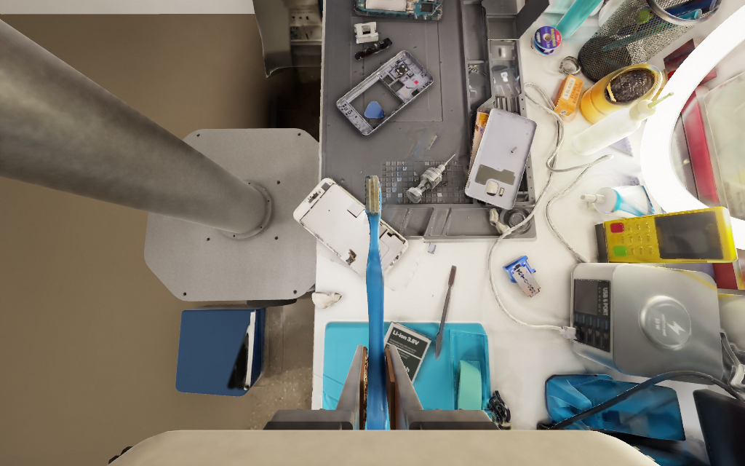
In camera coordinates, the silver charging station has a depth of 26.6 cm.
In camera coordinates, the yellow card reader has a depth of 28.1 cm.
In camera coordinates, the ring light has a depth of 26.9 cm.
In camera coordinates, the lavender phone back cover seen at (509,129) has a depth of 34.8 cm.
In camera coordinates, the blue toothbrush has a depth of 15.9 cm.
The width of the lavender phone back cover seen at (509,129) is 7.1 cm.
